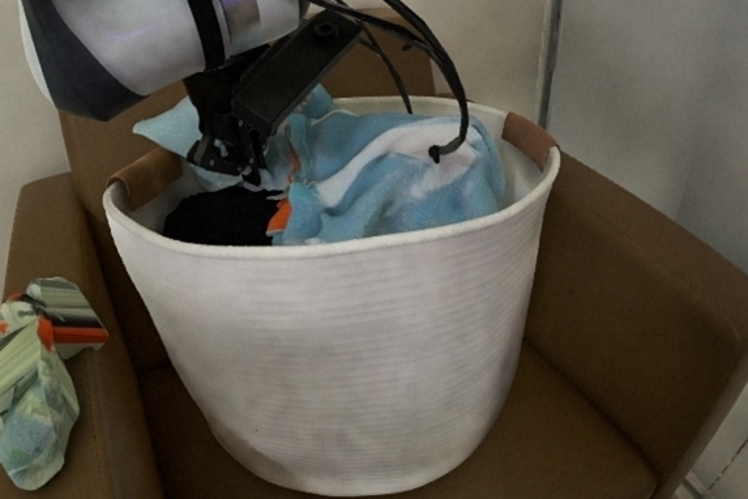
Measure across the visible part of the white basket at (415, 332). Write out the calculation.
Actual size ~ 33.9 cm
Edges: (160, 336), (532, 283)
Size in the image = sqrt((532 - 160)**2 + (336 - 283)**2) = 376 px
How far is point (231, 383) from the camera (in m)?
0.46
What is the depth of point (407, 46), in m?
0.52
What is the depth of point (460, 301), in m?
0.42
